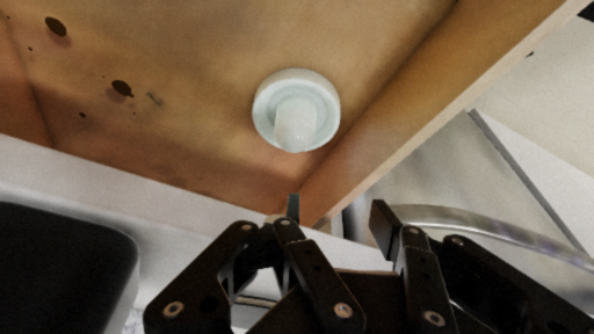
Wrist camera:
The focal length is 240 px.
What distance is point (96,21) from the camera at (cm)? about 23.2 cm
What depth would a depth sensor at the camera report for point (0,52) (cm)? about 24.4 cm
So how far is point (0,52) from point (464,34) (cm)? about 43.0 cm
